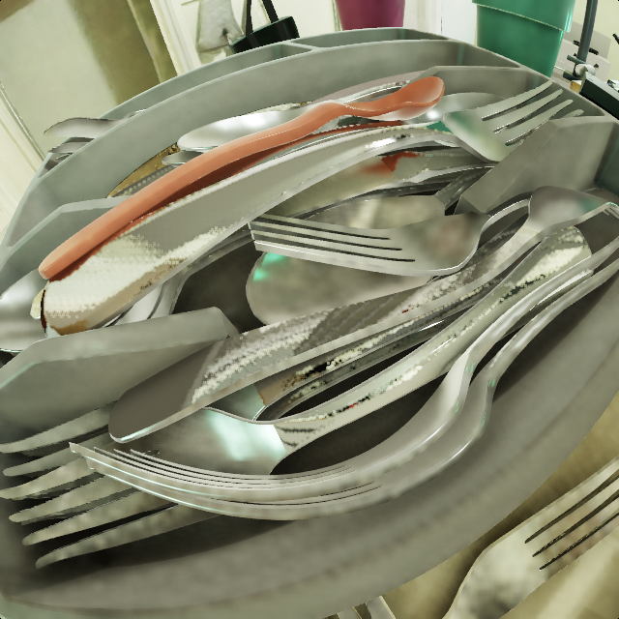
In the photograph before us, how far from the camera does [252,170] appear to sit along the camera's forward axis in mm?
66

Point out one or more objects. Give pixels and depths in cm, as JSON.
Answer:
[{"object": "fork", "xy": [290, 338], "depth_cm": 6.2}]

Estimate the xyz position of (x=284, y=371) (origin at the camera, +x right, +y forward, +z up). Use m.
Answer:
(-0.005, 0.065, -0.014)

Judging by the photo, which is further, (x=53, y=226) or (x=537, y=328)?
(x=53, y=226)

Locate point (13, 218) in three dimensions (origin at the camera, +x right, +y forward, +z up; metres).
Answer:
(-0.145, 0.091, 0.045)

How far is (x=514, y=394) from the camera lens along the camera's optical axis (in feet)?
0.197

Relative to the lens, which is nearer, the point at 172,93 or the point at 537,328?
the point at 537,328

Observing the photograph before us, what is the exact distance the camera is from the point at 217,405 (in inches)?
2.72

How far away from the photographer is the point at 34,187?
0.104 meters

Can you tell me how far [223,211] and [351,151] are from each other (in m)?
0.034

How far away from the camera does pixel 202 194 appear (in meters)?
0.066

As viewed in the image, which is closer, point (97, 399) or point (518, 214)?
point (97, 399)

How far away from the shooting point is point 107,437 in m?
0.064

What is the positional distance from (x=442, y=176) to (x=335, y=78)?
10.3 cm

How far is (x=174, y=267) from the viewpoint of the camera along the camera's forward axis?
0.205ft

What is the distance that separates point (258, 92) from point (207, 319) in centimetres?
13.5

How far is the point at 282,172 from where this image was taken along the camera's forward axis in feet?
0.214

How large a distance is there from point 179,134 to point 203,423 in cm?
14.5
